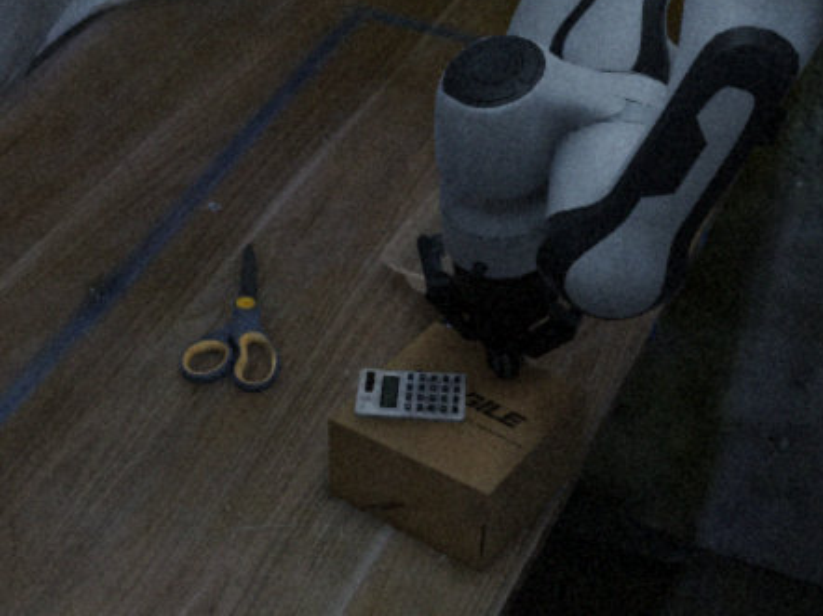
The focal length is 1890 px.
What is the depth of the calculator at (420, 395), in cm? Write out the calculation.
True size ≈ 8.5 cm
Edge pixels: (357, 392), (465, 398)
Size in pixels = √((465 - 357)² + (398 - 392)²) = 108 px
Depth = focal length · true size / size in pixels = 1890 · 8.5 / 108 = 148.8 cm
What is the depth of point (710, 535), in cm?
272.2
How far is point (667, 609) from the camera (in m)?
2.64
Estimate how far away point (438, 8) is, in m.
2.20
